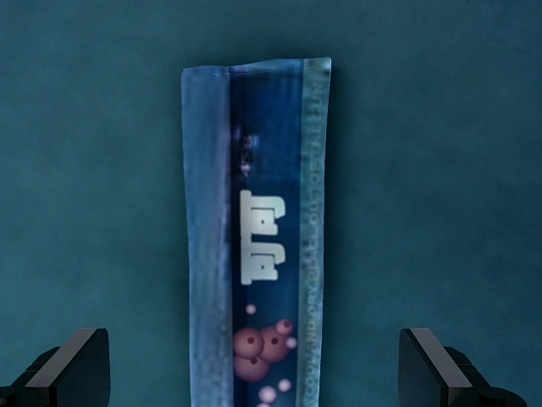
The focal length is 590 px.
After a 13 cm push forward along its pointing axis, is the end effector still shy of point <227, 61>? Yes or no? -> no
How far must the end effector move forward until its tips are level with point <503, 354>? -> 7.6 cm
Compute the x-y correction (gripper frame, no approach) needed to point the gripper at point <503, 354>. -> 9.9 cm right / 3.1 cm down
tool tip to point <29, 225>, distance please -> 12.1 cm
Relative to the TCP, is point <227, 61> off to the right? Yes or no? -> no
